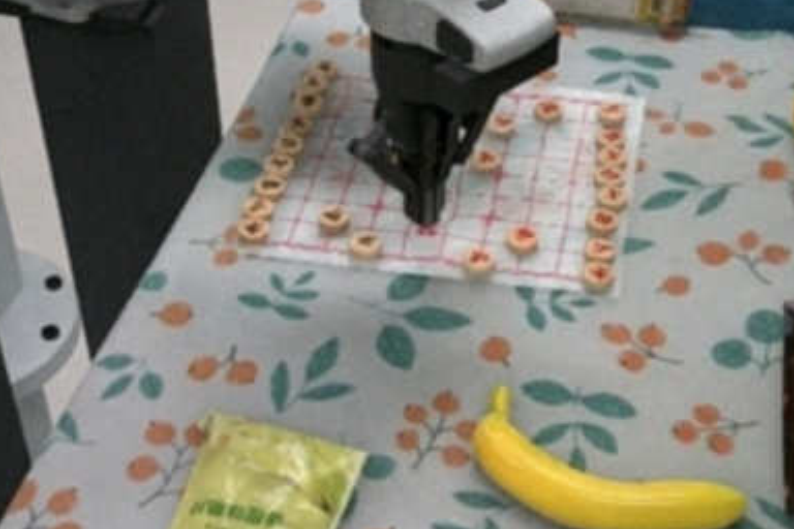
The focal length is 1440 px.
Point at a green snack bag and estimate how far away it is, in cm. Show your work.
Location: (236, 505)
Endpoints: (192, 470), (336, 528)
Span in the image = sqrt((336 - 192)**2 + (528 - 470)**2) = 155 px
Real span ~ 10.4 cm
Distance = focal length * real span / span in the image = 1440 * 10.4 / 155 = 96.6 cm
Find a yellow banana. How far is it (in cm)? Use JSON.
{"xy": [677, 515], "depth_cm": 87.9}
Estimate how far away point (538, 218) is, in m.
1.13
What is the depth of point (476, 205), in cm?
114.3
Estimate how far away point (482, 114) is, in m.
1.03
